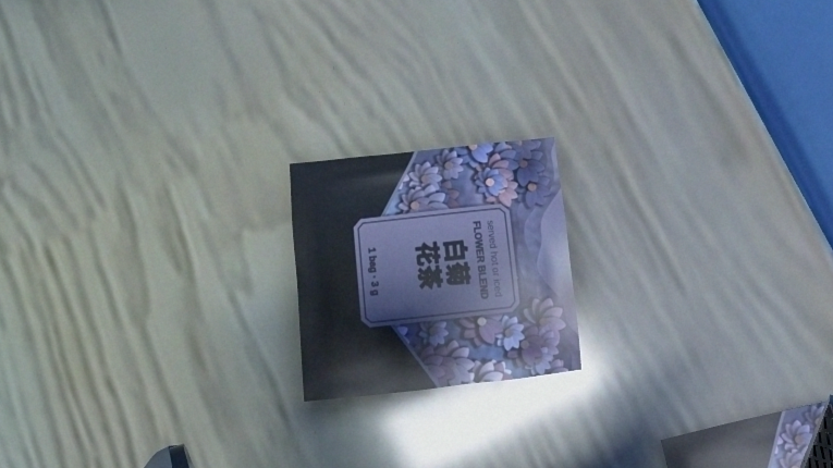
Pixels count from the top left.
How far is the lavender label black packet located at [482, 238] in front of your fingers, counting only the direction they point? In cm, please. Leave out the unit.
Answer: 8.2
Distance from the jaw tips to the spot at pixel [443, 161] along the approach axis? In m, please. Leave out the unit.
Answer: 0.101
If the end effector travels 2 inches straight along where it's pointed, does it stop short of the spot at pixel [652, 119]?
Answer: Yes
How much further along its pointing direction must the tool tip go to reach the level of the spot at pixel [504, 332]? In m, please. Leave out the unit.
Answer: 0.063
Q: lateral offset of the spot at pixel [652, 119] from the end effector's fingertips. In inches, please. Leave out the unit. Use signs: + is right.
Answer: 2.1
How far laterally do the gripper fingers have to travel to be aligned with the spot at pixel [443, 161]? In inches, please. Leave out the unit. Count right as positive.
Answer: -0.7
